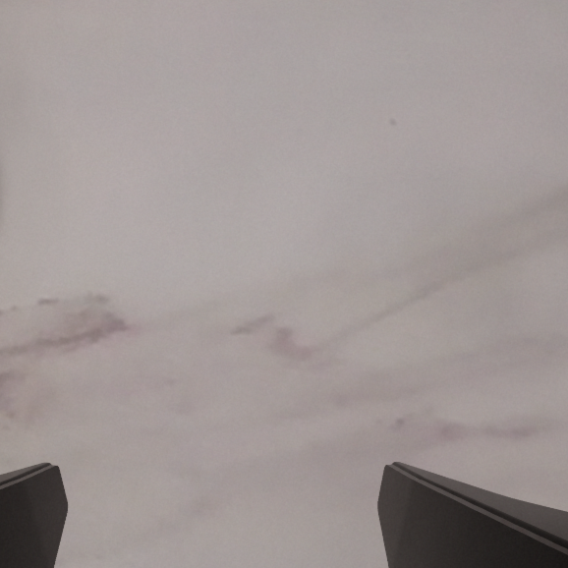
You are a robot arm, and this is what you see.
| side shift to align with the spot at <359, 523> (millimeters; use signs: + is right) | 61 |
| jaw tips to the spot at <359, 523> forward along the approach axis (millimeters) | 130 |
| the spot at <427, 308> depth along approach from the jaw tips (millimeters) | 215 |
